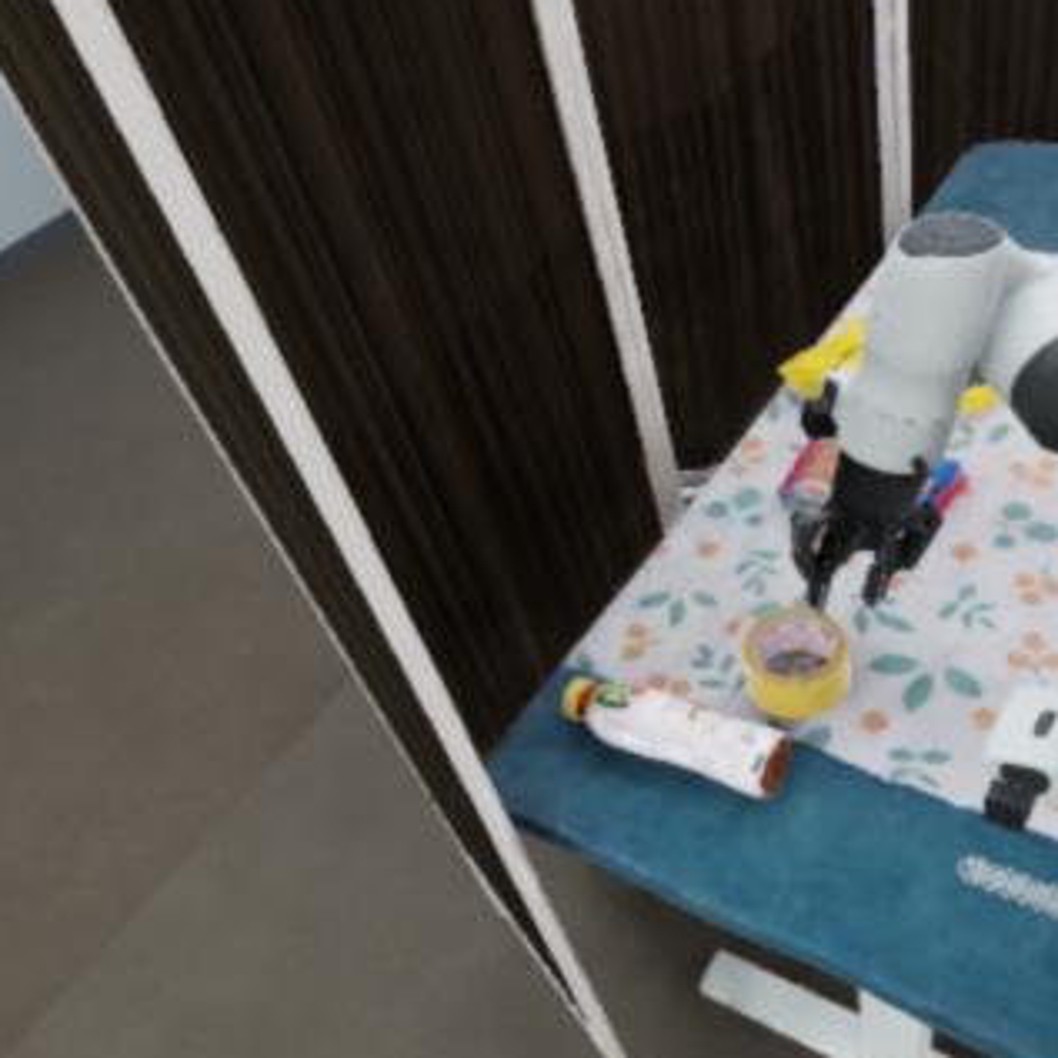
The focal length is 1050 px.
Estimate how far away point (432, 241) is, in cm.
109.2
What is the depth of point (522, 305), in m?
1.193
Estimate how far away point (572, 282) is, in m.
1.216
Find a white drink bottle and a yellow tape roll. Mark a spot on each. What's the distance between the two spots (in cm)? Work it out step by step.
White drink bottle: pixel (679, 725), depth ≈ 93.2 cm
Yellow tape roll: pixel (802, 702), depth ≈ 96.4 cm
Difference in the image plane ≈ 11.7 cm
Depth difference = 96.4 − 93.2 = 3.2 cm
Total distance = √(difference in the image plane² + depth difference²) = √(11.7² + 3.2²) = 12.1 cm
